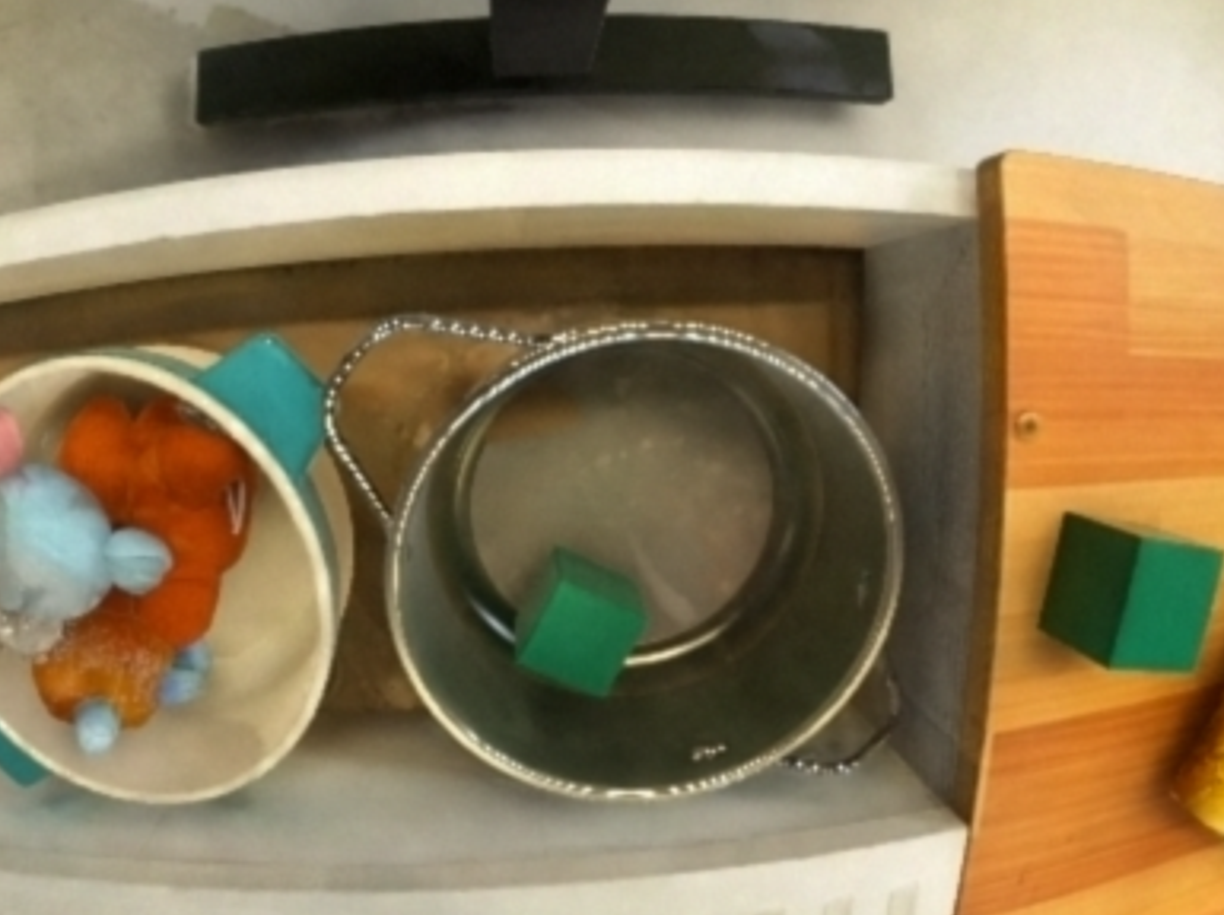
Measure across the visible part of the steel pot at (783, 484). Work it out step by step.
Physical size ≈ 13.0 cm
Edge pixels: (384, 557), (902, 557)
Size in the image = 902 − 384 = 518 px
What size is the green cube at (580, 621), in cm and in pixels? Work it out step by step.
Physical size ≈ 3.7 cm
Edge pixels: (553, 678), (607, 569)
Size in the image = √((607 − 553)² + (678 − 569)²) = 122 px
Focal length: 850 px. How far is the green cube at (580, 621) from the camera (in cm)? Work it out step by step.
Depth = focal length × physical size ÷ size in the image = 850 × 3.7 ÷ 122 = 25.8 cm
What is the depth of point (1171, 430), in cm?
18.1
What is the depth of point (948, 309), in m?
0.200
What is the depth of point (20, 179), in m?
0.622
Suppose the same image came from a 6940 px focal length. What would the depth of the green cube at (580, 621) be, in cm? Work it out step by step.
Depth = focal length × physical size ÷ size in the image = 6940 × 3.7 ÷ 122 = 210.5 cm
